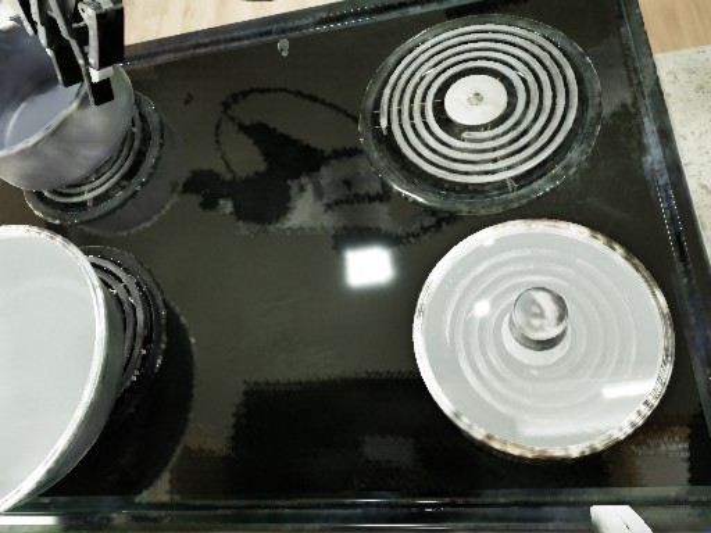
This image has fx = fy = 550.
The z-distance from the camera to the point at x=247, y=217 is 56.2 cm.
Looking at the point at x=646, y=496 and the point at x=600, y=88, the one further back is the point at x=600, y=88.
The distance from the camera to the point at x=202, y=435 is 48.9 cm.
